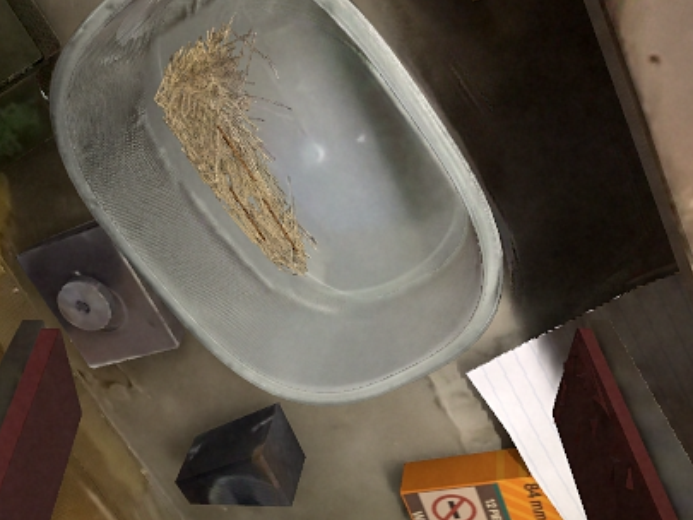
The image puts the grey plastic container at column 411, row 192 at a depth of 28.7 centimeters.
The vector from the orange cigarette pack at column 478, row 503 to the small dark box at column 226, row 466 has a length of 11.0 centimeters.
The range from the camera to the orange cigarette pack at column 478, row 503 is 33.2 centimeters.
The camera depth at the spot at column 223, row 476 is 33.4 centimeters.
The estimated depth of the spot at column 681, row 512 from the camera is 9.8 centimeters.
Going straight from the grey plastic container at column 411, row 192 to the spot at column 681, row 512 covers 19.8 centimeters.
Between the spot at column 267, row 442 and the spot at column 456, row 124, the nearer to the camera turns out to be the spot at column 456, row 124.
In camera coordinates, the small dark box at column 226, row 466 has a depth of 33.2 centimeters.
